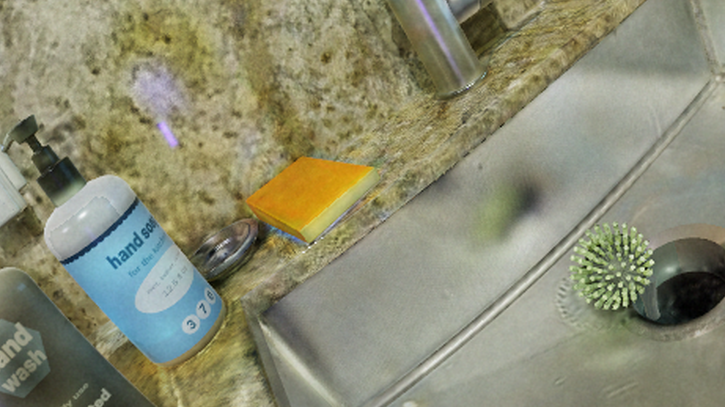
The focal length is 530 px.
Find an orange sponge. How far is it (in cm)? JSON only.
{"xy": [299, 198], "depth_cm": 40.1}
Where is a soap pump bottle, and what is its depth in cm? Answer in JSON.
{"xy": [131, 294], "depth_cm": 28.6}
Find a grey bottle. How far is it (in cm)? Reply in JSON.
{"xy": [8, 324], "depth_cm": 19.0}
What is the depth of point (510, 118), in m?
0.40
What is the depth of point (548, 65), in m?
0.41
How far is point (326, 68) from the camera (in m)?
0.48
